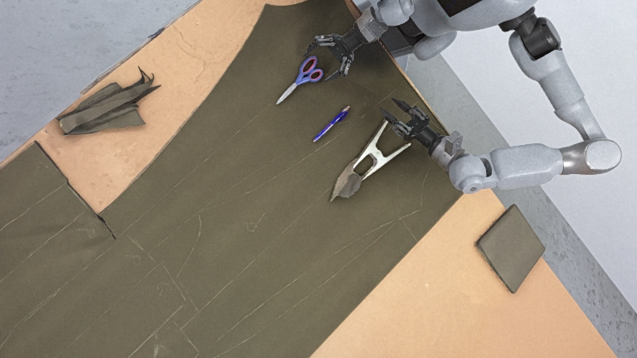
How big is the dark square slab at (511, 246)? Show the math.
Real span ≈ 18.8 cm
Opposite edges: (493, 223), (530, 270)
Span in the image = √((530 - 493)² + (270 - 223)²) = 60 px
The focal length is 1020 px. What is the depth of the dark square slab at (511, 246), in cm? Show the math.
Depth = focal length × real span / span in the image = 1020 × 18.8 / 60 = 319.6 cm
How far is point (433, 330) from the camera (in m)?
2.90
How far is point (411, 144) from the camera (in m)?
2.94
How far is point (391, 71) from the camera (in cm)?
293.4
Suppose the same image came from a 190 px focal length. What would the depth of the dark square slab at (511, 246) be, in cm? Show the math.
Depth = focal length × real span / span in the image = 190 × 18.8 / 60 = 59.5 cm
